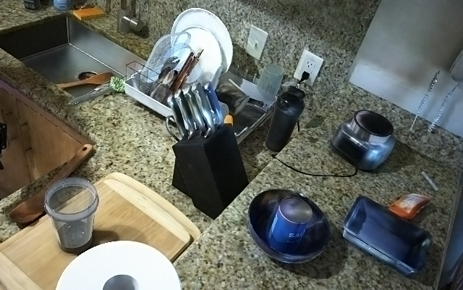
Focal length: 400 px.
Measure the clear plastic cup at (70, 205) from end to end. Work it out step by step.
Physical size: about 16.8 cm
Endpoints: (62, 250), (76, 177)
Apparent size = sqrt((76 - 62)^2 + (250 - 177)^2) = 74 px
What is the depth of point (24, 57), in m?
1.690
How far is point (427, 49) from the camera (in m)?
1.168
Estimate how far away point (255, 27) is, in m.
1.420
